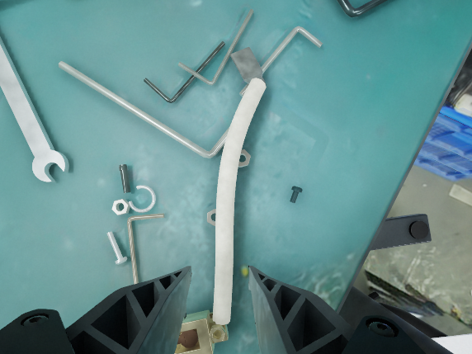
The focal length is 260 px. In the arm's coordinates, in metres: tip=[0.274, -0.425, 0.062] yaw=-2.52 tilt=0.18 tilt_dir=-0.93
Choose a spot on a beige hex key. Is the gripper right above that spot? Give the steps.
Beige hex key: at (137, 218)
Going straight down, the gripper lands at: (221, 276)
Offset right in the picture ~ -0.047 m
Offset up in the picture ~ 0.027 m
Picture right, in the arm's axes = (cos(yaw), sin(yaw)) = (cos(-2.52), sin(-2.52)) = (-0.813, -0.582)
Picture up, in the arm's axes = (-sin(yaw), cos(yaw)) = (0.582, -0.813)
Move = offset right * picture right + offset up * picture up = -0.047 * (-0.813, -0.582) + 0.027 * (0.582, -0.813) = (0.054, 0.005) m
New position = tip + move = (0.274, -0.425) + (0.054, 0.005) = (0.328, -0.420) m
Distance to move = sqrt(0.054**2 + 0.005**2) = 0.054 m
Lined up (within 0.02 m)? 0.054 >= 0.02, so no
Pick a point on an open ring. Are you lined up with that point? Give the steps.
Open ring: at (153, 200)
Going straight down, the gripper lands at: (221, 276)
Offset right in the picture ~ -0.038 m
Offset up in the picture ~ 0.037 m
Picture right, in the arm's axes = (cos(yaw), sin(yaw)) = (cos(-2.52), sin(-2.52)) = (-0.813, -0.582)
Picture up, in the arm's axes = (-sin(yaw), cos(yaw)) = (0.582, -0.813)
Move = offset right * picture right + offset up * picture up = -0.038 * (-0.813, -0.582) + 0.037 * (0.582, -0.813) = (0.052, -0.008) m
New position = tip + move = (0.274, -0.425) + (0.052, -0.008) = (0.326, -0.433) m
Distance to move = sqrt(0.052**2 + (-0.008)**2) = 0.053 m
Lined up (within 0.02 m)? 0.053 >= 0.02, so no
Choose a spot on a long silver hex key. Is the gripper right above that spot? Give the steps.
Long silver hex key: at (87, 82)
Going straight down, the gripper lands at: (221, 276)
Offset right in the picture ~ -0.075 m
Offset up in the picture ~ 0.101 m
Picture right, in the arm's axes = (cos(yaw), sin(yaw)) = (cos(-2.52), sin(-2.52)) = (-0.813, -0.582)
Picture up, in the arm's axes = (-sin(yaw), cos(yaw)) = (0.582, -0.813)
Move = offset right * picture right + offset up * picture up = -0.075 * (-0.813, -0.582) + 0.101 * (0.582, -0.813) = (0.120, -0.038) m
New position = tip + move = (0.274, -0.425) + (0.120, -0.038) = (0.394, -0.463) m
Distance to move = sqrt(0.120**2 + (-0.038)**2) = 0.126 m
Lined up (within 0.02 m)? 0.126 >= 0.02, so no
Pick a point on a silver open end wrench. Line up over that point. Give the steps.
Silver open end wrench: at (10, 79)
Going straight down, the gripper lands at: (221, 276)
Offset right in the picture ~ -0.116 m
Offset up in the picture ~ 0.100 m
Picture right, in the arm's axes = (cos(yaw), sin(yaw)) = (cos(-2.52), sin(-2.52)) = (-0.813, -0.582)
Picture up, in the arm's axes = (-sin(yaw), cos(yaw)) = (0.582, -0.813)
Move = offset right * picture right + offset up * picture up = -0.116 * (-0.813, -0.582) + 0.100 * (0.582, -0.813) = (0.153, -0.014) m
New position = tip + move = (0.274, -0.425) + (0.153, -0.014) = (0.427, -0.439) m
Distance to move = sqrt(0.153**2 + (-0.014)**2) = 0.154 m
Already lined up (within 0.02 m)? 0.154 >= 0.02, so no
